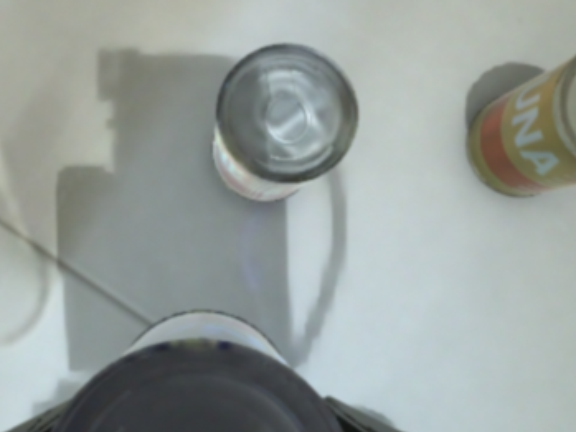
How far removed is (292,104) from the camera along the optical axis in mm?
226

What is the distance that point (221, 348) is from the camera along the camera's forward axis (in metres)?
0.096

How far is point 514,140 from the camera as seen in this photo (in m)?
0.272

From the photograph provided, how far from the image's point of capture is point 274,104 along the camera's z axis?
223mm

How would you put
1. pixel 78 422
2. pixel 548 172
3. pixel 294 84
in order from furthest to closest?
pixel 548 172
pixel 294 84
pixel 78 422

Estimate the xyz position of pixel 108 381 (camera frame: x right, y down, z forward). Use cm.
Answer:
(-3.1, 2.8, 9.6)

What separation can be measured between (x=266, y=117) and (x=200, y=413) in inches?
5.58

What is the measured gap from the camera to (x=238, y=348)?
0.317 ft

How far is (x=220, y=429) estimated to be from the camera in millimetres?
99

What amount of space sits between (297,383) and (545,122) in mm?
191

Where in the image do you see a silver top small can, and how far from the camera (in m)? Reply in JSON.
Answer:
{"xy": [278, 136], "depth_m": 0.222}

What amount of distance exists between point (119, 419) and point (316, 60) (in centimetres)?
16.7

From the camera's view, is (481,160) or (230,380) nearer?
(230,380)

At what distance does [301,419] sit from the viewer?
0.100m

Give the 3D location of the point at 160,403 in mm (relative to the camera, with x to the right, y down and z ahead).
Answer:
(-22, 32, 98)

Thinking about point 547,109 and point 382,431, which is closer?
point 382,431

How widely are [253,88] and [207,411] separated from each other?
0.150 m

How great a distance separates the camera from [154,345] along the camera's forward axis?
9.5cm
